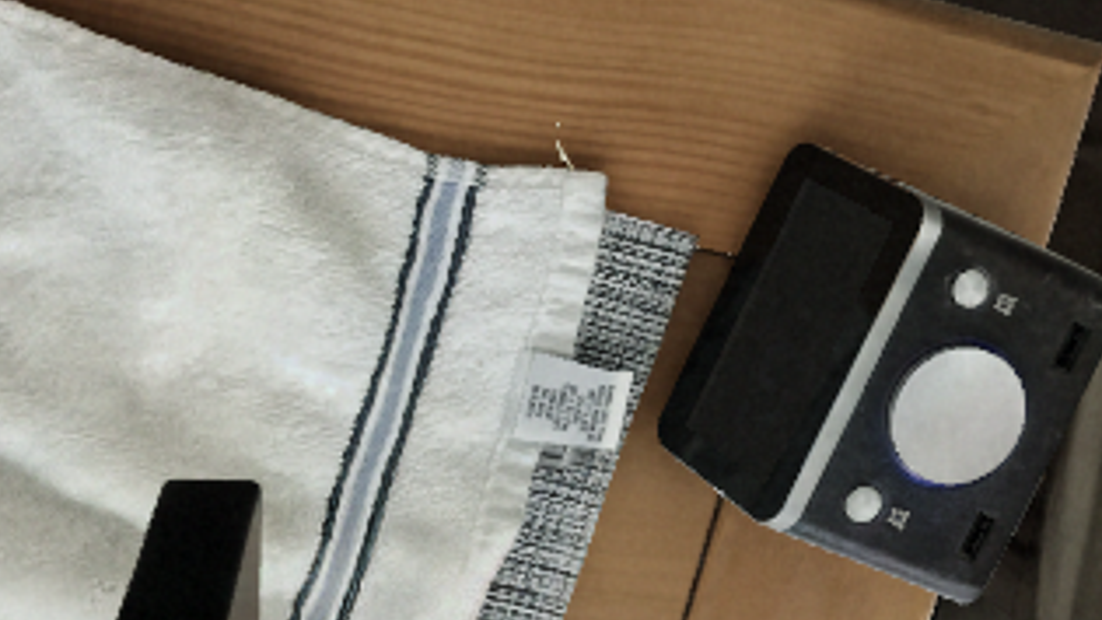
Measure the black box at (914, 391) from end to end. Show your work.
Real size ≈ 10.1 cm
Opposite edges: (719, 294), (1049, 459)
Apparent size = √((1049 − 719)² + (459 − 294)²) = 369 px
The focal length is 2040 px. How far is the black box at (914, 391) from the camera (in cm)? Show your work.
Depth = focal length × real size ÷ apparent size = 2040 × 10.1 ÷ 369 = 55.8 cm
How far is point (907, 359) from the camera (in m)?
0.544
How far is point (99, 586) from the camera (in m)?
0.559
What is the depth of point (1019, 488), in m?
0.561
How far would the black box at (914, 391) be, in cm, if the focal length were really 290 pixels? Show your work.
Depth = focal length × real size ÷ apparent size = 290 × 10.1 ÷ 369 = 7.9 cm
